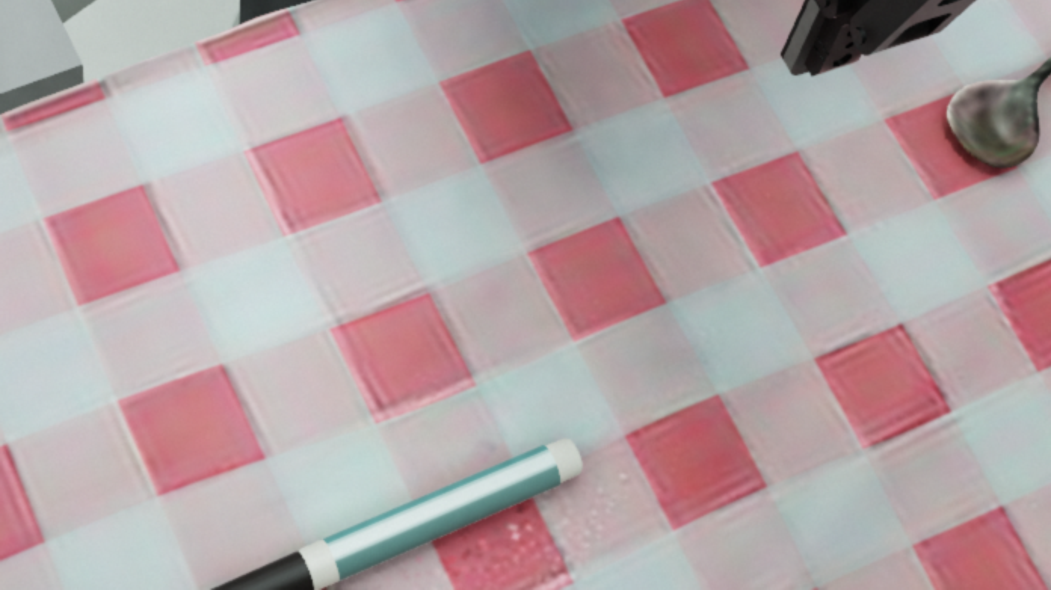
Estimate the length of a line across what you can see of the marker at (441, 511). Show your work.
True span ≈ 10.6 cm
Opposite edges: (308, 569), (579, 453)
Apparent span = √((579 - 308)² + (569 - 453)²) = 295 px
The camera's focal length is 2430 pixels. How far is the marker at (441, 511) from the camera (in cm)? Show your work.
Depth = focal length × true span / apparent span = 2430 × 10.6 / 295 = 87.3 cm
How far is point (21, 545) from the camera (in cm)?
84.3
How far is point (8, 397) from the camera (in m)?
0.873
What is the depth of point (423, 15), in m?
0.987
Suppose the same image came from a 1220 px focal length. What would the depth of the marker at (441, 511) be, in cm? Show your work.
Depth = focal length × true span / apparent span = 1220 × 10.6 / 295 = 43.8 cm
